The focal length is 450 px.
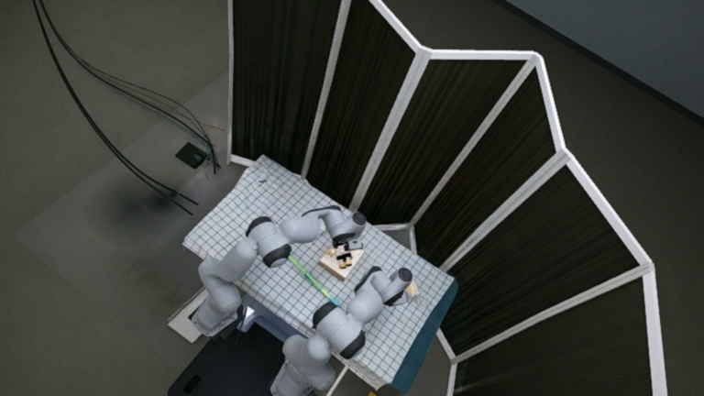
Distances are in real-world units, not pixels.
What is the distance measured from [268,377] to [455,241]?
135.1 centimetres

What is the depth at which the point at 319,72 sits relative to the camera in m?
2.415

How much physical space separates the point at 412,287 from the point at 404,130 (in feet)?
2.763

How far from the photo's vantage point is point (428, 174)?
273.7cm

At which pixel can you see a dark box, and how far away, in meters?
[193, 158], 3.301 meters

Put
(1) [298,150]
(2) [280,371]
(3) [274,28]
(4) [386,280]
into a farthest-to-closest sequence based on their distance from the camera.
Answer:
(1) [298,150]
(3) [274,28]
(2) [280,371]
(4) [386,280]

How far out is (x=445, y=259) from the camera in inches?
106.65

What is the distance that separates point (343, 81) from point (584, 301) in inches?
60.91

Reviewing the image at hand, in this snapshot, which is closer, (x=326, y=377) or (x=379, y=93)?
(x=326, y=377)

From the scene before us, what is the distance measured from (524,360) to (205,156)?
8.235ft

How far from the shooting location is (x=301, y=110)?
8.894 feet

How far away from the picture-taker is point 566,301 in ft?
6.193

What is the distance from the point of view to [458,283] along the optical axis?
2.622m

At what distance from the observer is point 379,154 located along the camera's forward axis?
242.1cm

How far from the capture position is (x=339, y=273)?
2.378 meters

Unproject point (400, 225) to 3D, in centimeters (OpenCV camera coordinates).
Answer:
(36.1, 21.0, 334.5)

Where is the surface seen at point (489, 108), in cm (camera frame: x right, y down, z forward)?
(68.9, -44.9, 224.4)

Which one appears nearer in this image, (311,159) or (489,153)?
(489,153)
